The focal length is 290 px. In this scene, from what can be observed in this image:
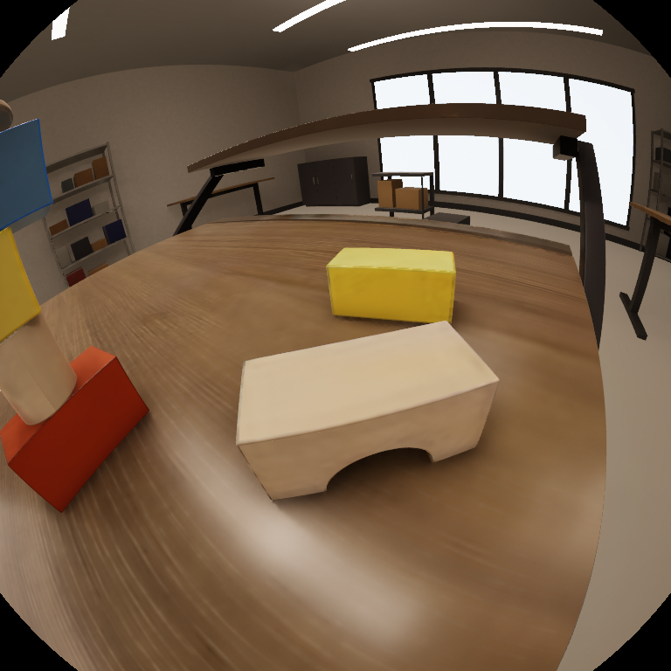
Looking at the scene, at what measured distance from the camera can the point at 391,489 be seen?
0.07m

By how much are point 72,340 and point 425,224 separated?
37.4 centimetres

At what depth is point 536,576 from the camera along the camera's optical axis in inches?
1.59

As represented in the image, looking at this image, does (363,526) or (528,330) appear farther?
(528,330)

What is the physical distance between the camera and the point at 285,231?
13.39 inches

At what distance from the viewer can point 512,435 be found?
77mm

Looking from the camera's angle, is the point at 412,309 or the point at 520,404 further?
the point at 412,309

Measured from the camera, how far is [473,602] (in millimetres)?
40

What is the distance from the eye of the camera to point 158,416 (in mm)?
101

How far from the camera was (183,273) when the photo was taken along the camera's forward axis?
0.854 feet

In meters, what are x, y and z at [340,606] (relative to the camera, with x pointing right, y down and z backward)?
(0.001, 0.061, -0.045)

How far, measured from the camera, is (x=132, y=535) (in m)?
0.06

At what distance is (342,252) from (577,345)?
0.427 ft

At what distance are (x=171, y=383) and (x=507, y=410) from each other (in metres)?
0.14

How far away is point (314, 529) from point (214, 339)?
0.367 ft

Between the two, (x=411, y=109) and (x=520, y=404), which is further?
(x=411, y=109)

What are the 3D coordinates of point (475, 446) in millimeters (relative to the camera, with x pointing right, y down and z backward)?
(42, 33, -76)
